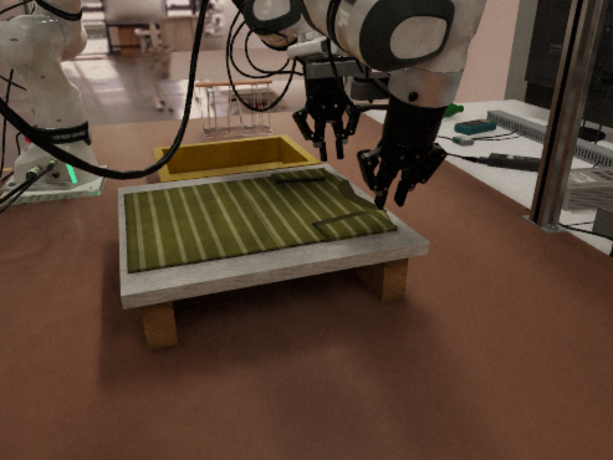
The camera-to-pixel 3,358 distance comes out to 25.7 inches.
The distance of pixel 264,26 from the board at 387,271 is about 19.7 inches.
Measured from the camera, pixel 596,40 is 33.8 inches away.
